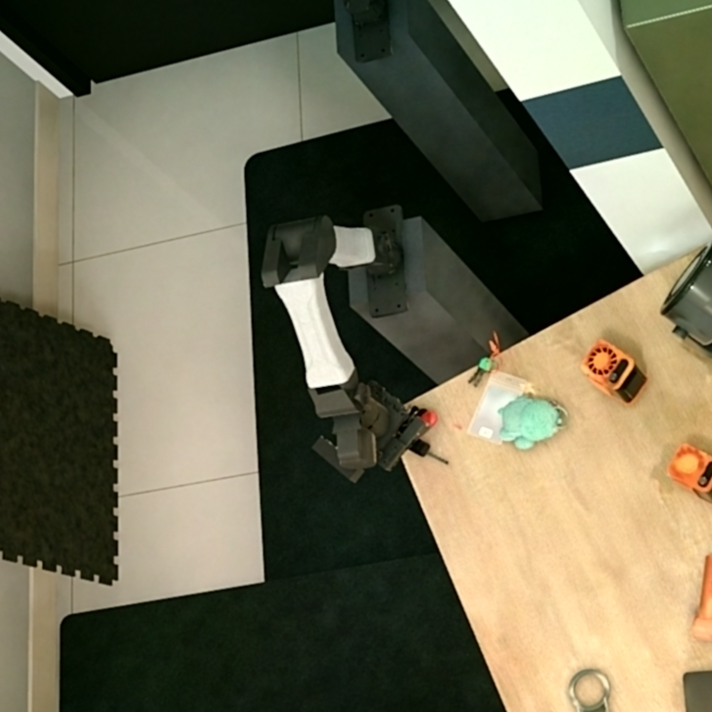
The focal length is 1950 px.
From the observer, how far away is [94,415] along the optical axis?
4.387 meters

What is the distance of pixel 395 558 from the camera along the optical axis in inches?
160.32

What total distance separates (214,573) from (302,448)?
1.087 feet

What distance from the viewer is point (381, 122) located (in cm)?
443.4

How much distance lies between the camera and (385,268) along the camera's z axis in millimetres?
3320

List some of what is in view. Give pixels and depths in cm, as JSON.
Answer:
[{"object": "mini fan", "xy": [608, 375], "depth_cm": 310.0}, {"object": "teal plush keychain", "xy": [520, 420], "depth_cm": 319.4}]

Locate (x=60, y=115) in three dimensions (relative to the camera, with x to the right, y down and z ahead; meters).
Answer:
(-0.730, -0.595, 4.807)

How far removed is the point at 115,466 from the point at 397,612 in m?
0.792

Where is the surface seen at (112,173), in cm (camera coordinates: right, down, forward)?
(-58.7, -43.8, 468.7)

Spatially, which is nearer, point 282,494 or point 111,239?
point 282,494

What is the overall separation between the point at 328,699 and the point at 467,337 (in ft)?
3.073

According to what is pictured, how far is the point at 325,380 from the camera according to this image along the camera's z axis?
3014 mm

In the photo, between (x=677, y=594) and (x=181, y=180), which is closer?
(x=677, y=594)

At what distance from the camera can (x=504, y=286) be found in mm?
4179

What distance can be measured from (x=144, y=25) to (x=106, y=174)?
0.380 metres

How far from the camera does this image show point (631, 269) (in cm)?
407.8

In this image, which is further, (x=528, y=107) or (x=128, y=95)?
(x=128, y=95)

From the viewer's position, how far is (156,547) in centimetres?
430.6
